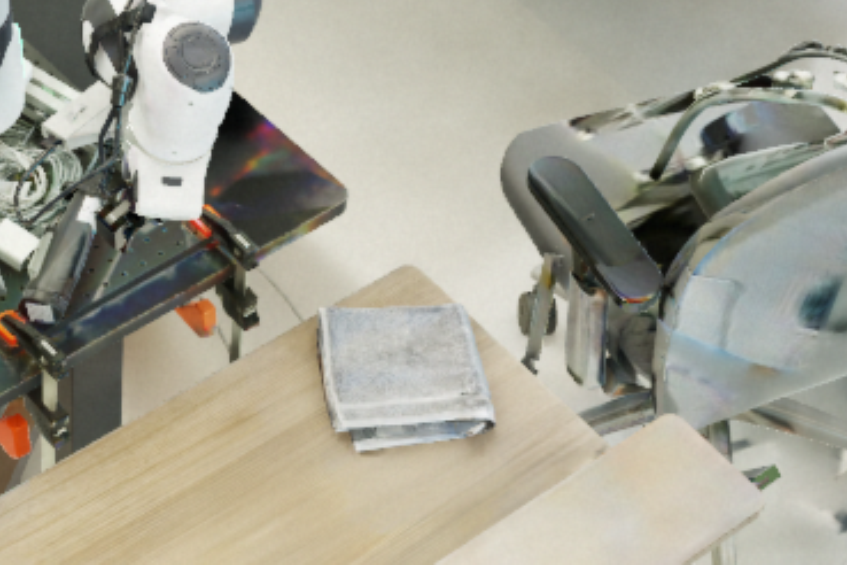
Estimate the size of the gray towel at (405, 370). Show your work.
Real size ~ 17.8 cm
Edges: (321, 381), (481, 361)
Apparent size = sqrt((481 - 321)**2 + (381 - 361)**2) = 161 px
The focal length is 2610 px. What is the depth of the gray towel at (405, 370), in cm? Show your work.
Distance from the camera = focal length * real size / apparent size = 2610 * 17.8 / 161 = 288.6 cm
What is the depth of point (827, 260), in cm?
306.7
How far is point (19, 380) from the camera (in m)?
2.76
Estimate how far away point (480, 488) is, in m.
2.79
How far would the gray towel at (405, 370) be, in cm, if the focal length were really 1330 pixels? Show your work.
Distance from the camera = focal length * real size / apparent size = 1330 * 17.8 / 161 = 147.0 cm
